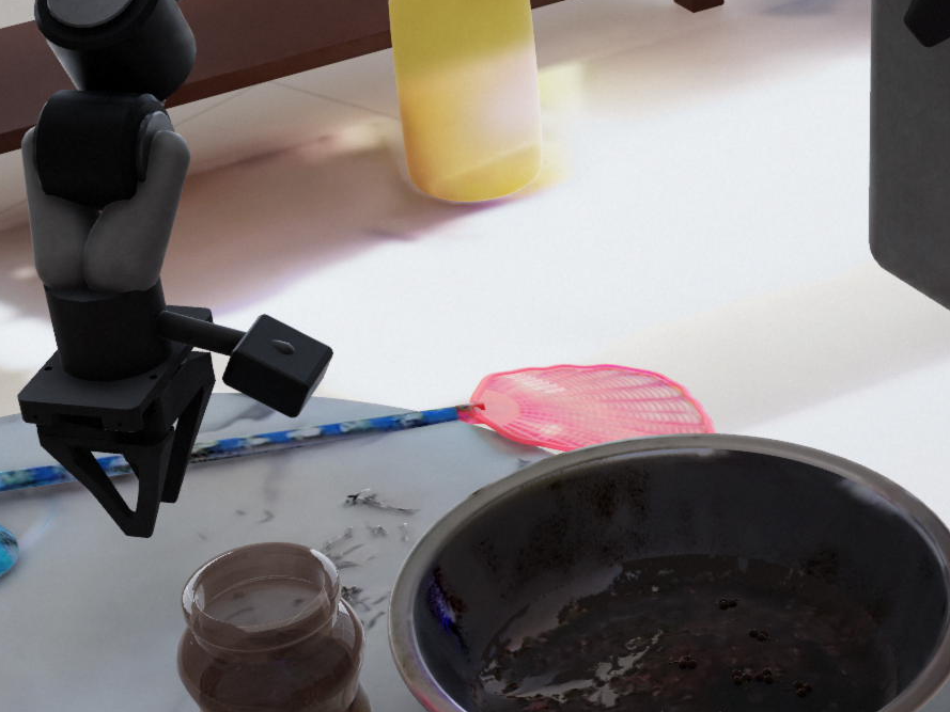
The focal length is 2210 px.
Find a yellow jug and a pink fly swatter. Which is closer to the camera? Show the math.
Yellow jug: at (487, 53), depth ~ 243.0 cm
Pink fly swatter: at (638, 401), depth ~ 135.2 cm
Comparison: 135.2 < 243.0
Closer to the camera: pink fly swatter
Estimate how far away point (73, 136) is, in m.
1.06
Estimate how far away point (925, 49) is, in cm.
113.1
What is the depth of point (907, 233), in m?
1.20
